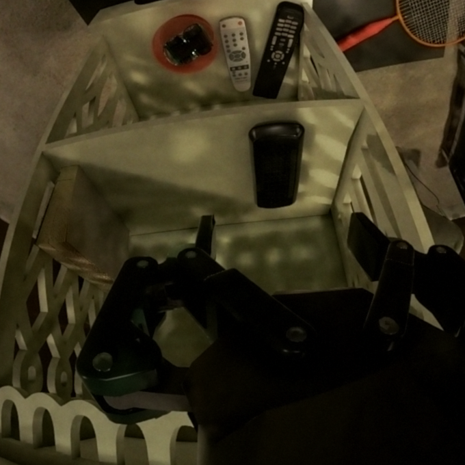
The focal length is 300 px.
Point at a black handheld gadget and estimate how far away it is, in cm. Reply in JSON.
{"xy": [282, 156], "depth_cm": 32.5}
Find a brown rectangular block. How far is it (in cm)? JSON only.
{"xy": [75, 203], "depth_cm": 31.3}
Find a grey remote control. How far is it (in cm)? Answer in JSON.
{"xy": [236, 69], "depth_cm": 54.7}
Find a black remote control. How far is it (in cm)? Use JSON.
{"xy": [269, 86], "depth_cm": 58.4}
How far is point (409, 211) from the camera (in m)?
0.224
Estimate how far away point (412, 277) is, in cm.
9.1
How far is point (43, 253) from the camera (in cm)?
29.3
